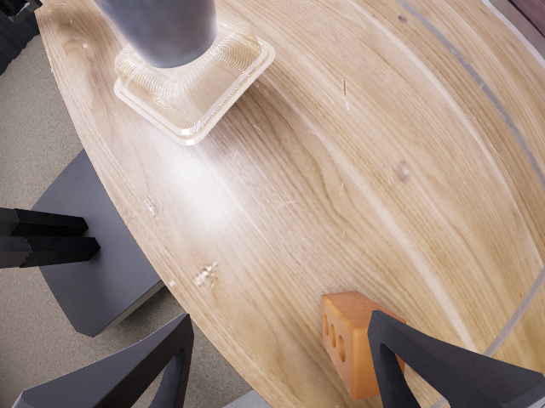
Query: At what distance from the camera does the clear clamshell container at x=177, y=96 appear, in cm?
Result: 19.0 cm.
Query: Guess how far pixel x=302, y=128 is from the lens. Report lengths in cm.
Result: 27.8 cm.
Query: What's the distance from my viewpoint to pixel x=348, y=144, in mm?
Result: 277 mm.
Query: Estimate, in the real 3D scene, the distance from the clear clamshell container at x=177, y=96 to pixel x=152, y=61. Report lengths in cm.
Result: 3.5 cm.
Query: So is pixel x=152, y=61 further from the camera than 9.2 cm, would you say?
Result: Yes.
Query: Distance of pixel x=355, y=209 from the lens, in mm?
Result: 269 mm.
